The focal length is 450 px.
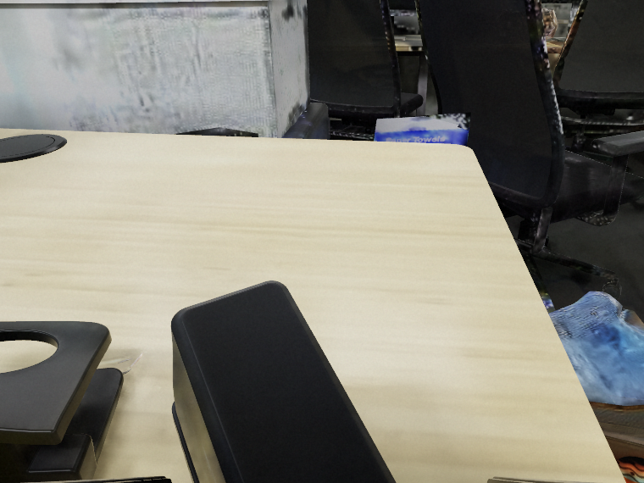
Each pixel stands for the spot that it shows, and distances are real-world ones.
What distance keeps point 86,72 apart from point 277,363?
0.74 meters

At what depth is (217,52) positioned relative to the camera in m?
0.65

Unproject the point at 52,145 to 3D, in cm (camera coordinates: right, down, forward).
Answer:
(-26.9, -9.8, 47.2)

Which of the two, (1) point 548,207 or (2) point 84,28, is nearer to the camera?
(2) point 84,28

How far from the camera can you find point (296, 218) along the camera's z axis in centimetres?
32.5

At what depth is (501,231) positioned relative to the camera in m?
0.30

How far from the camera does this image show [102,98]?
71.8cm

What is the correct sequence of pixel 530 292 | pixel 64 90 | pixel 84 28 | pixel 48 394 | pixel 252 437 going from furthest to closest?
pixel 64 90, pixel 84 28, pixel 530 292, pixel 48 394, pixel 252 437

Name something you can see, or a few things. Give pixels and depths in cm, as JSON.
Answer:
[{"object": "black power adapter", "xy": [284, 414], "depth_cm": 9.8}]

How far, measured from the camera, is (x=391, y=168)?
40.5 centimetres

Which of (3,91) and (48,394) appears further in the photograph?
(3,91)

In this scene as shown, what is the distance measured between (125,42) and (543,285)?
1.36 m

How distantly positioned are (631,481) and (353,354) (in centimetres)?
92.4

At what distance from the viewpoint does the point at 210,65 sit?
665 millimetres

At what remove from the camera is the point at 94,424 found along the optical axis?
0.18 meters

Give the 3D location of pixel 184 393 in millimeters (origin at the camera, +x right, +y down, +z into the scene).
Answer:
(-34, 38, 118)

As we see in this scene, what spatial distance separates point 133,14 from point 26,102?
0.24 m

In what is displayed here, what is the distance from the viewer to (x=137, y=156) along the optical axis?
0.45 m
